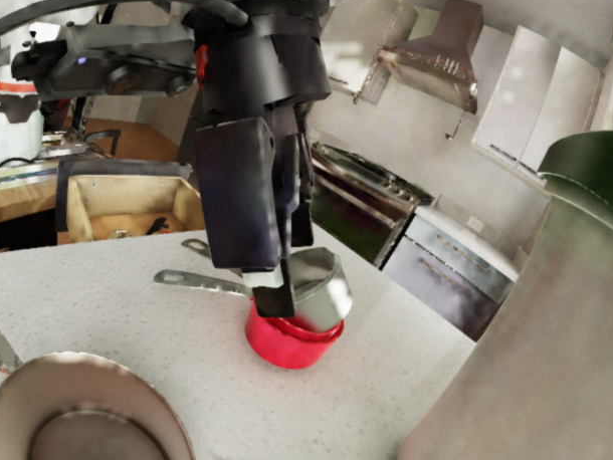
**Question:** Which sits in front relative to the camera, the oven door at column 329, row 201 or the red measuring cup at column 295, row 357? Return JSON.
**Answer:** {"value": "red measuring cup"}

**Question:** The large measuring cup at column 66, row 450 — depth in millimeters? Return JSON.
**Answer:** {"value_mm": 69}

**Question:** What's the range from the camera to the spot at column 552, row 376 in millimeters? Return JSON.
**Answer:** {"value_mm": 62}

